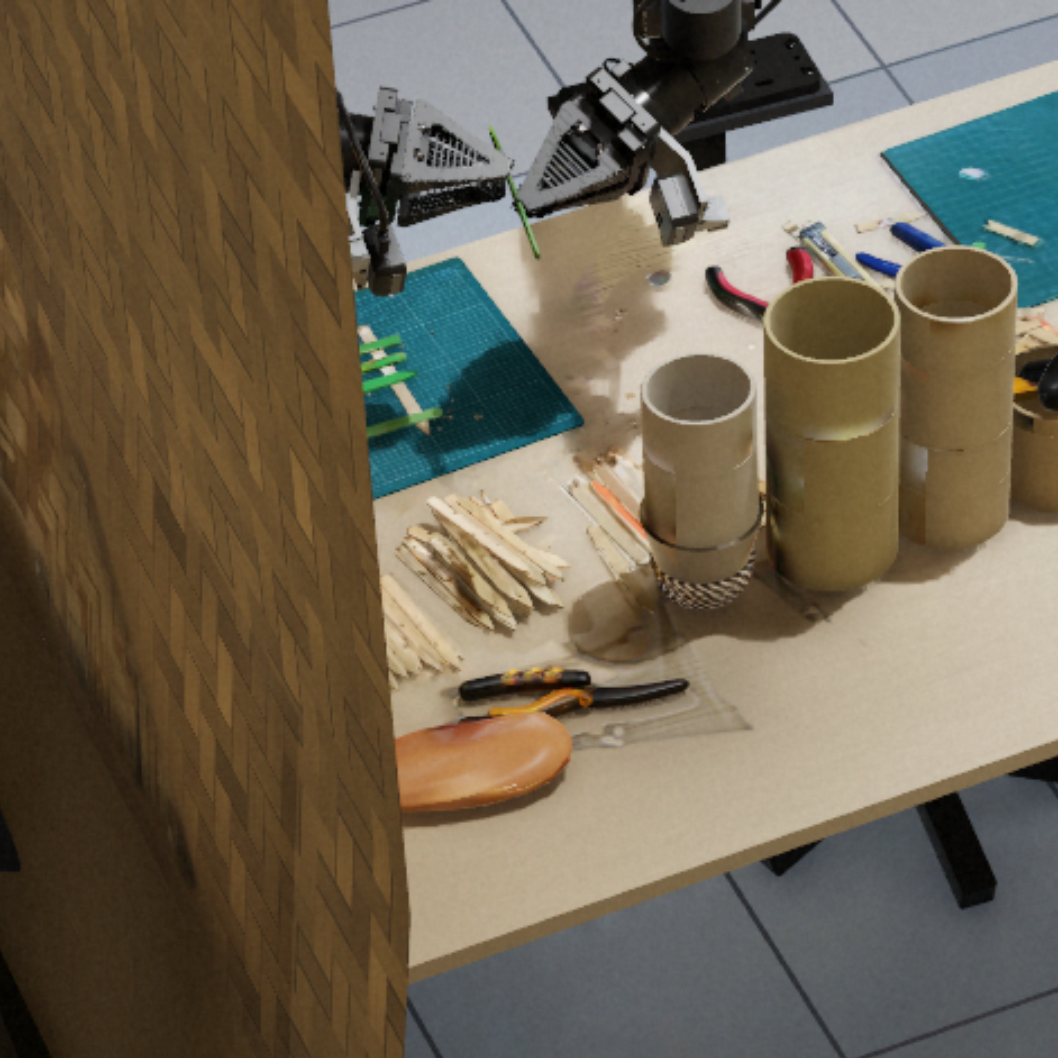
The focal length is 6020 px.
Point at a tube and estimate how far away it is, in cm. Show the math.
Location: (823, 526)
Opposite edges: (832, 276), (832, 590)
Apparent span = 590 - 276 = 314 px
Actual span ~ 23.2 cm
Depth = focal length * actual span / apparent span = 6020 * 23.2 / 314 = 444.8 cm
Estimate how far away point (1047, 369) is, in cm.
430.4
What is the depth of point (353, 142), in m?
4.20
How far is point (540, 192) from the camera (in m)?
4.29
